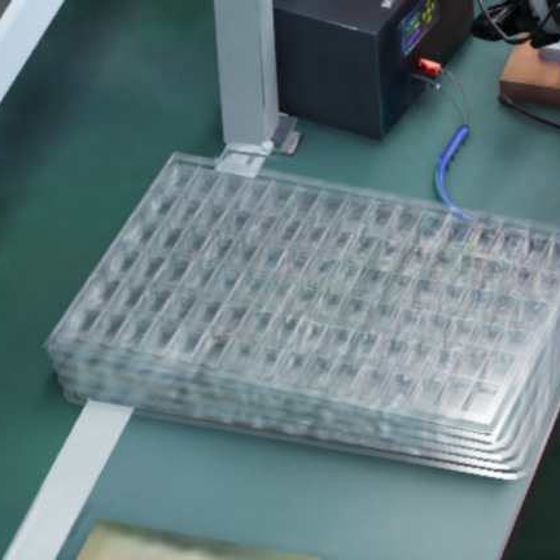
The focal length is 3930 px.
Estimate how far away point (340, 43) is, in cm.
361.1
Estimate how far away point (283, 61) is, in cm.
365.9
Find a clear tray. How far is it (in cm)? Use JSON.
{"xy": [375, 294], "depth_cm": 338.5}
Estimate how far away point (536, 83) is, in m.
3.687
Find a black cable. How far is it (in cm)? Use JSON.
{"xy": [510, 105], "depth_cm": 368.7}
